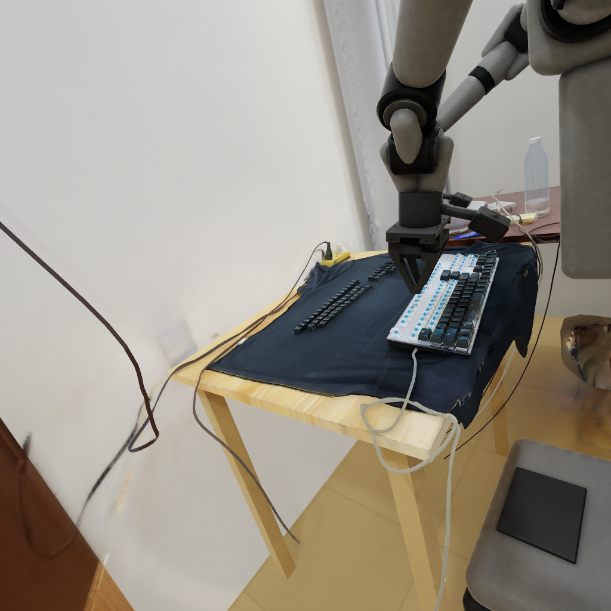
Taking depth into account, the clear bottle near column 540, row 204 and the dark brown cord near column 58, row 277 are 119.0 cm apart.
From the look of it, point column 236, row 349 is 80.3 cm from the camera.
Looking at point column 505, row 432 and the grey keyboard cable near column 407, row 401, the camera sits closer to the grey keyboard cable near column 407, row 401.
Relative to the camera, the dark brown cord near column 58, row 277 sits at a depth of 55.3 cm.
Of the clear bottle near column 540, row 204 and point column 543, row 530, the one with the larger depth is the clear bottle near column 540, row 204.
From point column 432, row 17 to point column 505, row 432 it is 123.8 cm.
